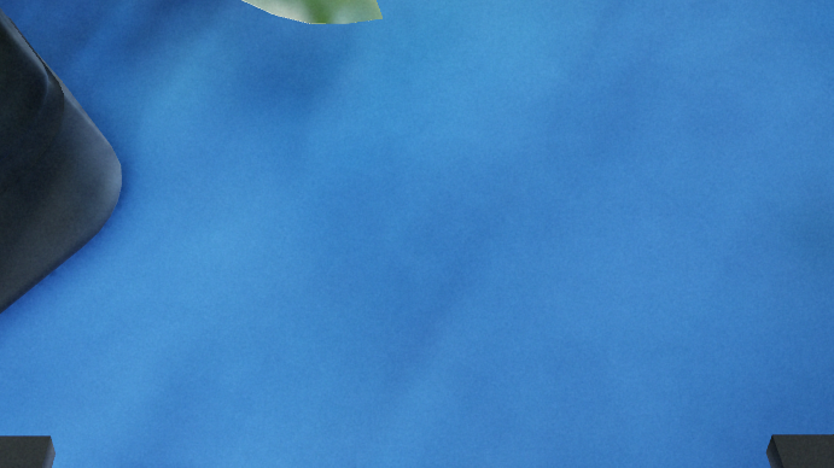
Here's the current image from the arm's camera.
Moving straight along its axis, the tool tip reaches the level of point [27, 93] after 17 centimetres.
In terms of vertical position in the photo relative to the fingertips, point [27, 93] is further up.
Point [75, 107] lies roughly 23 centimetres from the fingertips.
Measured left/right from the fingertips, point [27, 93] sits 10 centimetres to the left.
